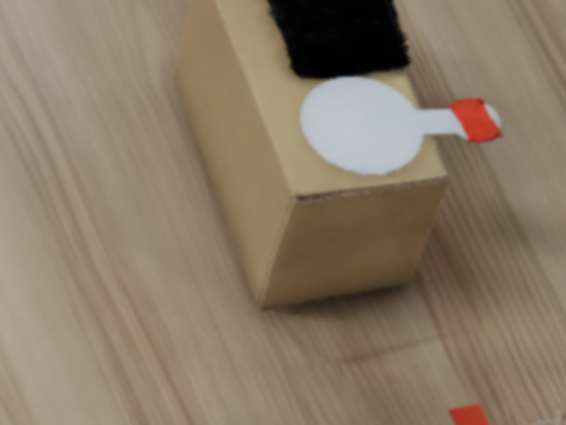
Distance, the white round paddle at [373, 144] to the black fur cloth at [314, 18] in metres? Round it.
About 0.1 meters.
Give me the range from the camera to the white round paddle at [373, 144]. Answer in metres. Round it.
About 2.5 meters.
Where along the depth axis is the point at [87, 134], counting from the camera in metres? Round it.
About 2.6 meters.
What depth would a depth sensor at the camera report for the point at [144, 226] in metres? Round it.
About 2.6 meters.
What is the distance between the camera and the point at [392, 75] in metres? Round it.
About 2.6 meters.
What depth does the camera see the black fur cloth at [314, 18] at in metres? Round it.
About 2.6 meters.
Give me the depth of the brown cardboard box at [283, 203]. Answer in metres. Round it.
About 2.5 meters.
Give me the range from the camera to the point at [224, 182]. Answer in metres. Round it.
About 2.6 meters.
